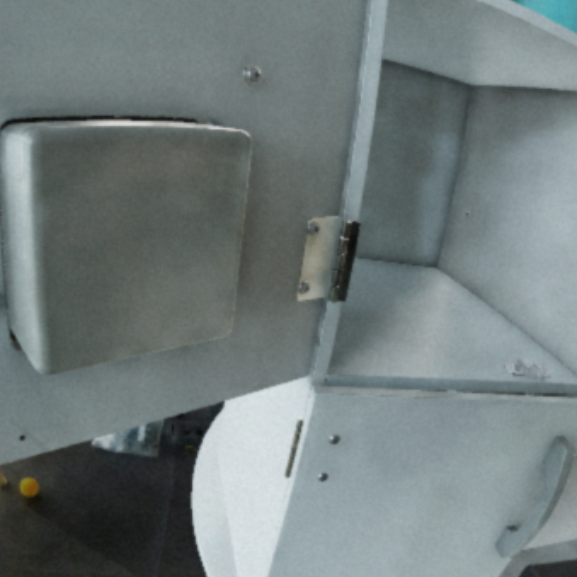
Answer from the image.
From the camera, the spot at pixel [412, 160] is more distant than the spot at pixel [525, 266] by 10.2 centimeters.
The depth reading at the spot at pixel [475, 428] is 31.8 centimeters.
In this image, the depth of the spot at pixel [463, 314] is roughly 45.2 centimeters.
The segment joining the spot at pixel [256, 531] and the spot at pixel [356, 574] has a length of 9.6 centimeters.
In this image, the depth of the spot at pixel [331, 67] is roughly 22.4 centimeters.
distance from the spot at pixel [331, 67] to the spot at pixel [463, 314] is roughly 29.8 centimeters
